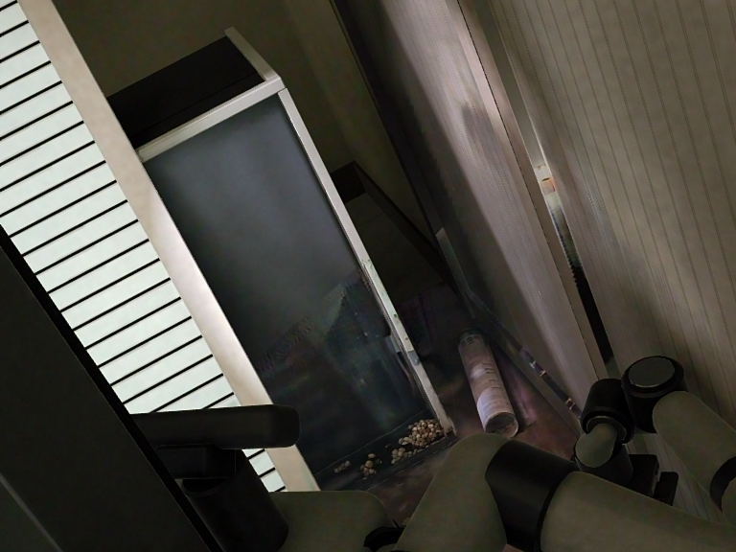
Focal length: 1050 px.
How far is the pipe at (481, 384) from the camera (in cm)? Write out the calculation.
True size ≈ 6.2 cm
Endpoints: (470, 389), (502, 378)
Size in pixels = √((502 − 470)² + (389 − 378)²) = 34 px
Distance = focal length × true size / size in pixels = 1050 × 6.2 / 34 = 191.5 cm
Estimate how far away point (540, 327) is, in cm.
171.2
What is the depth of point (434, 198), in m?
2.036
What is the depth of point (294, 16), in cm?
259.4
